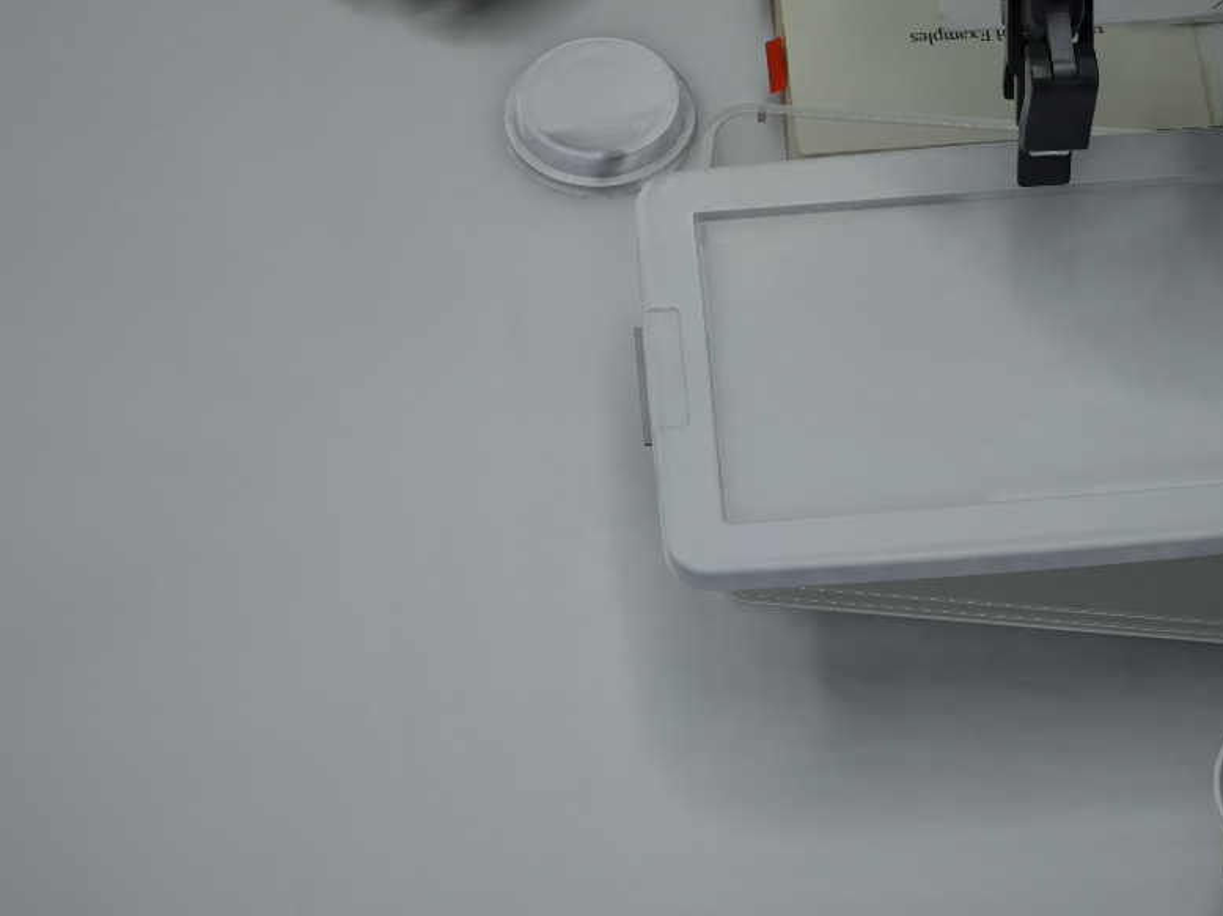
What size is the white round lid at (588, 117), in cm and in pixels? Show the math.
Physical size ≈ 8.8 cm
Edge pixels: (501, 117), (697, 117)
Apparent size = 697 − 501 = 196 px
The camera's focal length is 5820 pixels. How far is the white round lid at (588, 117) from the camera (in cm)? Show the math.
Depth = focal length × physical size / apparent size = 5820 × 8.8 / 196 = 261.3 cm
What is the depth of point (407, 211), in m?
2.592
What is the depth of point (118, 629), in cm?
245.0
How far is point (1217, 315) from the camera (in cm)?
239.8
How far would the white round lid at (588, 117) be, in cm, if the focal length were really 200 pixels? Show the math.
Depth = focal length × physical size / apparent size = 200 × 8.8 / 196 = 9.0 cm
